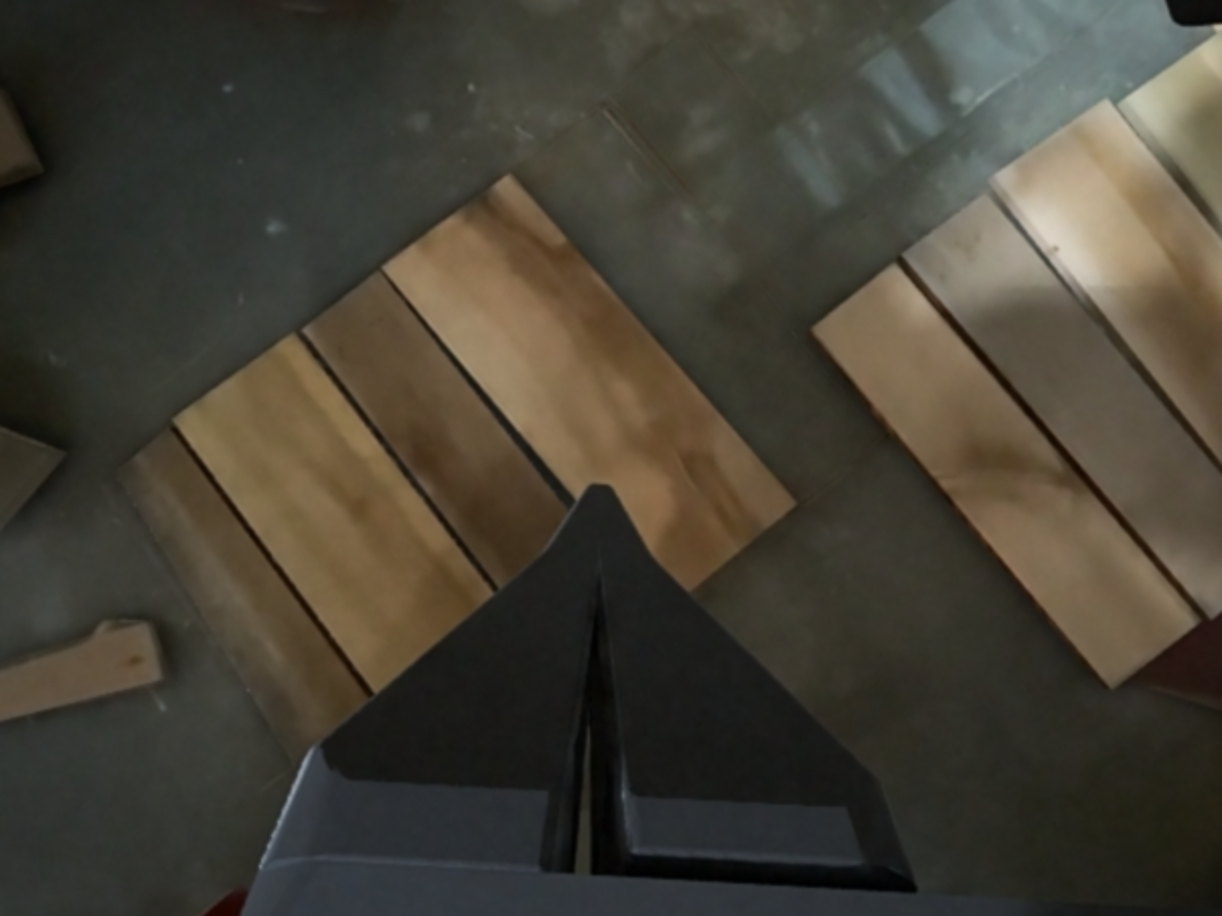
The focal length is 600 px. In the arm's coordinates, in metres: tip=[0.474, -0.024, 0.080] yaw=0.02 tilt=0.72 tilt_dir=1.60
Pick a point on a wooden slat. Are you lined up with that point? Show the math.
Wooden slat: pixel (1058, 359)
Where the gripper would land if lowered straight down: (599, 513)
Error right in the picture ≈ 0.218 m
Error up in the picture ≈ 0.086 m
Picture right, in the arm's axes = (cos(yaw), sin(yaw)) = (cos(0.02), sin(0.02)) = (1.000, 0.020)
Picture up, in the arm's axes = (-sin(yaw), cos(yaw)) = (-0.020, 1.000)
Move = error right × picture right + error up × picture up = 0.218 × (1.000, 0.020) + 0.086 × (-0.020, 1.000) = (0.216, 0.090) m
Goal = tip + move = (0.474, -0.024) + (0.216, 0.090) = (0.690, 0.066) m
Length of the move = √(0.216² + 0.090²) = 0.234 m
Lined up (within 0.02 m)? 0.234 ≥ 0.02, so no
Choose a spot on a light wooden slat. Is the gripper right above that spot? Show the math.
Light wooden slat: pixel (955, 388)
Where the gripper would land if lowered straight down: (599, 513)
Error right in the picture ≈ 0.168 m
Error up in the picture ≈ 0.070 m
Picture right, in the arm's axes = (cos(yaw), sin(yaw)) = (cos(0.02), sin(0.02)) = (1.000, 0.020)
Picture up, in the arm's axes = (-sin(yaw), cos(yaw)) = (-0.020, 1.000)
Move = error right × picture right + error up × picture up = 0.168 × (1.000, 0.020) + 0.070 × (-0.020, 1.000) = (0.167, 0.073) m
Goal = tip + move = (0.474, -0.024) + (0.167, 0.073) = (0.641, 0.049) m
Length of the move = √(0.167² + 0.073²) = 0.182 m
Lined up (within 0.02 m)? 0.182 ≥ 0.02, so no
